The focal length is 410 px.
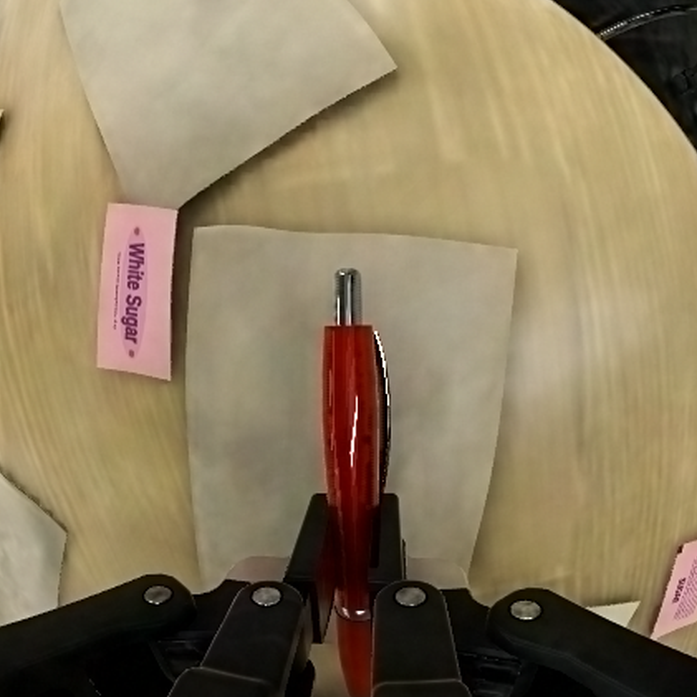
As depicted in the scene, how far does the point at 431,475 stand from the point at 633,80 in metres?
0.172

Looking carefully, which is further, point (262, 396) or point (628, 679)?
point (262, 396)

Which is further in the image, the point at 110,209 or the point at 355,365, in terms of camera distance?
the point at 110,209

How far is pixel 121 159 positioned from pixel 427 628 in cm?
16.5

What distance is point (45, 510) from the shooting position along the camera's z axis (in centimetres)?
15.6

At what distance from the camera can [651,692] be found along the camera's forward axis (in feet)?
0.094

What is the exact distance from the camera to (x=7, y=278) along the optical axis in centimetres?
14.3

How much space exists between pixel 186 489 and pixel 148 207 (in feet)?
0.340

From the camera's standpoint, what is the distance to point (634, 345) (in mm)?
123

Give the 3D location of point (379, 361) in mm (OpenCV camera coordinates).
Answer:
(7, 3, 94)

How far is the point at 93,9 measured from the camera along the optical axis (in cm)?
12.1

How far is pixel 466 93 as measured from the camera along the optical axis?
0.118 meters

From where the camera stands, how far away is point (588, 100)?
0.372 ft

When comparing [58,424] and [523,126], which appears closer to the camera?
[523,126]

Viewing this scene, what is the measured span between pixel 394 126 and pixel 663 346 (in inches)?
4.98

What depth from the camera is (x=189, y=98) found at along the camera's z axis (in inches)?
4.77

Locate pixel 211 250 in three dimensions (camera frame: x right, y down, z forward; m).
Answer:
(-0.046, -0.032, 0.129)

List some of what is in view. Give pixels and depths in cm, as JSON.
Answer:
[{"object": "red pen", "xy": [345, 361], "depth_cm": 8.6}]
